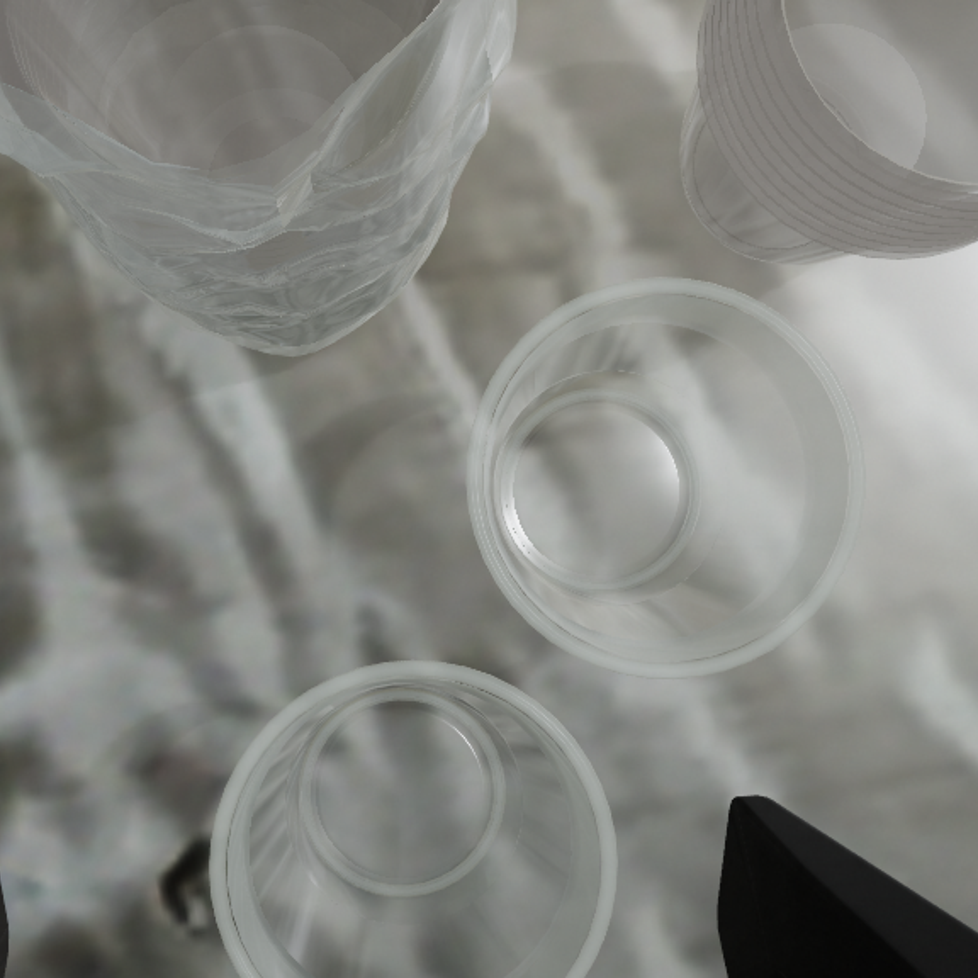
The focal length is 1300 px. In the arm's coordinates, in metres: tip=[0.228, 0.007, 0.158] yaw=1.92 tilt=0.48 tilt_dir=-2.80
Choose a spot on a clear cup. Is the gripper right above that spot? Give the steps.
Clear cup: pixel (406, 807)
Where the gripper would land: (362, 723)
Error right in the picture ≈ 0.006 m
Error up in the picture ≈ -0.012 m
Picture right, in the arm's axes = (cos(yaw), sin(yaw)) = (cos(1.92), sin(1.92)) = (-0.342, 0.940)
Picture up, in the arm's axes = (-sin(yaw), cos(yaw)) = (-0.940, -0.342)
Move = error right × picture right + error up × picture up = 0.006 × (-0.342, 0.940) + (-0.012) × (-0.940, -0.342) = (0.009, 0.010) m
Target = tip + move = (0.228, 0.007) + (0.009, 0.010) = (0.237, 0.017) m
Length of the move = √(0.009² + 0.010²) = 0.013 m
Lined up (within 0.02 m)? 0.013 < 0.02, so yes
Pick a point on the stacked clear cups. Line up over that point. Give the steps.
Stacked clear cups: pixel (393, 148)
Where the gripper would land: (362, 723)
Error right in the picture ≈ 0.004 m
Error up in the picture ≈ 0.057 m
Picture right, in the arm's axes = (cos(yaw), sin(yaw)) = (cos(1.92), sin(1.92)) = (-0.342, 0.940)
Picture up, in the arm's axes = (-sin(yaw), cos(yaw)) = (-0.940, -0.342)
Move = error right × picture right + error up × picture up = 0.004 × (-0.342, 0.940) + 0.057 × (-0.940, -0.342) = (-0.055, -0.016) m
Target = tip + move = (0.228, 0.007) + (-0.055, -0.016) = (0.173, -0.009) m
Length of the move = √((-0.055)² + (-0.016)²) = 0.057 m
Lined up to begin with (within 0.02 m)? 0.057 ≥ 0.02, so no
